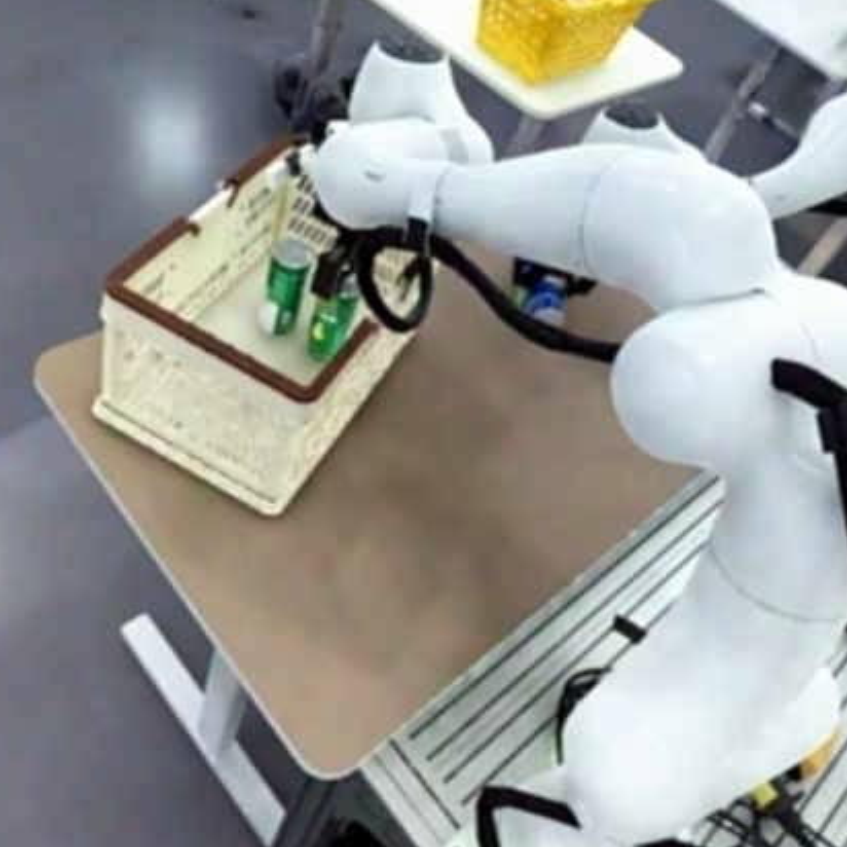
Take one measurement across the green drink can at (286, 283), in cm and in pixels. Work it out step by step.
Physical span: about 13.8 cm
Endpoints: (276, 337), (295, 238)
Span in the image = sqrt((295 - 276)^2 + (337 - 238)^2) = 101 px
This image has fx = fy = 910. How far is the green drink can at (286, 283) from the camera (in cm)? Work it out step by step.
Distance = focal length * physical span / span in the image = 910 * 13.8 / 101 = 124.3 cm
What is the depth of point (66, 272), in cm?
237.5
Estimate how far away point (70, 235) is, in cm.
246.7
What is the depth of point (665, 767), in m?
0.675
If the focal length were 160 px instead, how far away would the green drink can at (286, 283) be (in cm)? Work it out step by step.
Distance = focal length * physical span / span in the image = 160 * 13.8 / 101 = 21.9 cm
